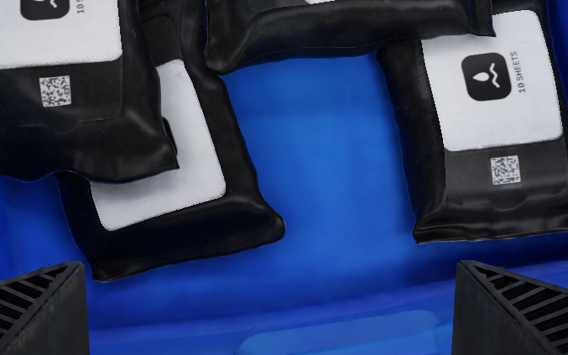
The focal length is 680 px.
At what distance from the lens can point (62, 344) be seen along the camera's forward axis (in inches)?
4.28

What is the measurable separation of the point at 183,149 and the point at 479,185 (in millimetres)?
130

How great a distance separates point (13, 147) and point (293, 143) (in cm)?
12.5

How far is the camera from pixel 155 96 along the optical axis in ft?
0.929

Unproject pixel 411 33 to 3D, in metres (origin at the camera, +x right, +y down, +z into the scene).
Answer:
(0.057, -0.064, 0.309)

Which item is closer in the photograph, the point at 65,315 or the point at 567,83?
the point at 65,315

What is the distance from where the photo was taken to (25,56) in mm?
275

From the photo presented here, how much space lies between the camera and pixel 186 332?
277 millimetres

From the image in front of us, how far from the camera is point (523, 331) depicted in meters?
0.094

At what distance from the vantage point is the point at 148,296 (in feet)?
1.003

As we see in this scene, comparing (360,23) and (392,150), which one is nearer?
(360,23)

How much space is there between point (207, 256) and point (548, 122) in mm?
161

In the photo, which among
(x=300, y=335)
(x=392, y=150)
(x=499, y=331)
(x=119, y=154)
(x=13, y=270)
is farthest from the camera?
(x=392, y=150)

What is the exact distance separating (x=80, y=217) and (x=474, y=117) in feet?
0.583

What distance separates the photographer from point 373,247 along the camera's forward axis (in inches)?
12.55

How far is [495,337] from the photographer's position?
104 mm

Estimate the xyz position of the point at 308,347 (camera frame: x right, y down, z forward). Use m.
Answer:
(0.009, 0.061, 0.244)
